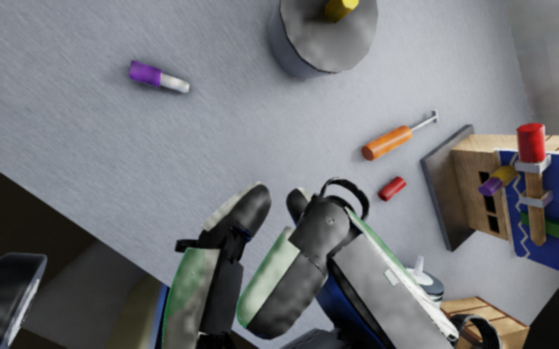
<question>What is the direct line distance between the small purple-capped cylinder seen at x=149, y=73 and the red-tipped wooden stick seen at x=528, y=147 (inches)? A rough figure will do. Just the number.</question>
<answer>15</answer>
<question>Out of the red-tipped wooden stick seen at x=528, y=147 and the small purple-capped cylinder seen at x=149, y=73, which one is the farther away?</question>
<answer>red-tipped wooden stick</answer>
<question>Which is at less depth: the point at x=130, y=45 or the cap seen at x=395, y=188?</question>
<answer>point at x=130, y=45</answer>
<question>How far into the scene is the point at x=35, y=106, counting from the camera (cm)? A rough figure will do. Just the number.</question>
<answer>18</answer>
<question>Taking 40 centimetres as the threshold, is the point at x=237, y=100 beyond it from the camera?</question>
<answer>No.</answer>
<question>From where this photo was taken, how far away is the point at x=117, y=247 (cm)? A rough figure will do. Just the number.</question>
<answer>22</answer>
